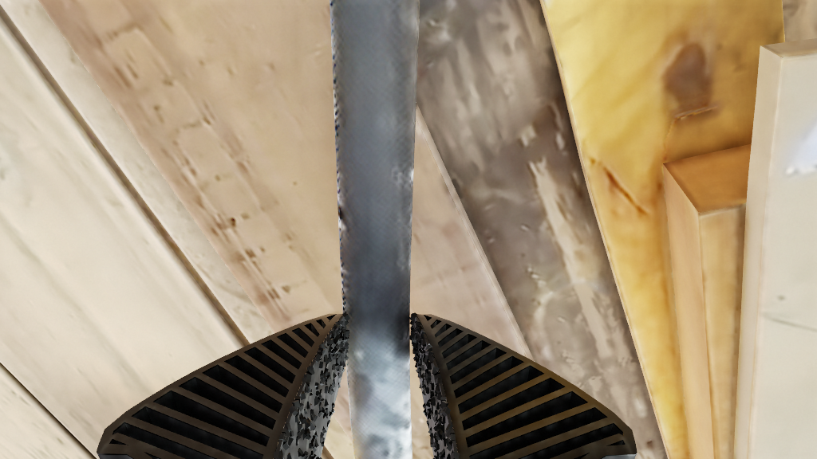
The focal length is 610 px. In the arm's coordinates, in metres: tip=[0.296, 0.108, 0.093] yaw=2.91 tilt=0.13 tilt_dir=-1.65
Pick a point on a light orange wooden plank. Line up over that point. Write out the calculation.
Light orange wooden plank: at (706, 374)
Going straight down, the gripper lands at: (394, 170)
Gap right in the image ≈ 0.097 m
Gap up in the image ≈ -0.056 m
Image right, in the arm's axes = (cos(yaw), sin(yaw)) = (cos(2.91), sin(2.91)) = (-0.973, 0.230)
Image up, in the arm's axes = (-sin(yaw), cos(yaw)) = (-0.230, -0.973)
Move = gap right * image right + gap up * image up = 0.097 * (-0.973, 0.230) + (-0.056) * (-0.230, -0.973) = (-0.082, 0.077) m
Goal = tip + move = (0.296, 0.108) + (-0.082, 0.077) = (0.214, 0.185) m
Distance to move = sqrt((-0.082)^2 + 0.077^2) = 0.112 m
Lined up to begin with (within 0.02 m)? 0.112 >= 0.02, so no
